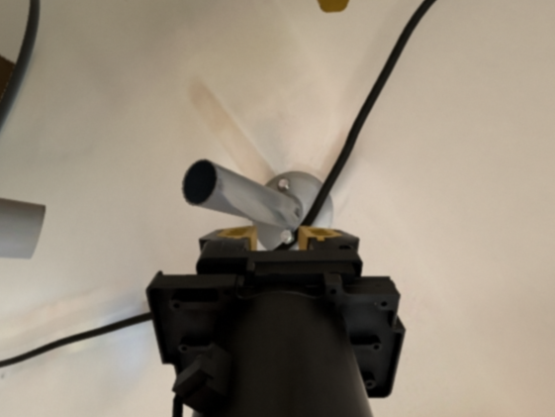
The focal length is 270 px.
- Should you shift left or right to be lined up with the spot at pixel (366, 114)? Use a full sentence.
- Relative to the gripper, the spot at pixel (366, 114) is on the right.
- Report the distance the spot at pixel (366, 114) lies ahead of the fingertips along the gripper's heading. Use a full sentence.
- The along-axis distance from the fingertips to the spot at pixel (366, 114) works out to 0.041 m.
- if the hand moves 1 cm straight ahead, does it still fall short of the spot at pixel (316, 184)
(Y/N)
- Y.
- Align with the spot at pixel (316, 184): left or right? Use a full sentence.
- In the photo, the spot at pixel (316, 184) is found to the right of the gripper.
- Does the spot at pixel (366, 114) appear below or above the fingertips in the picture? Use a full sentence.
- The spot at pixel (366, 114) appears above the fingertips in the picture.
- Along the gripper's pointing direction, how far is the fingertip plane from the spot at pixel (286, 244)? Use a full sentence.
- For the fingertips to be even with the spot at pixel (286, 244), the arm must advance 0.006 m.
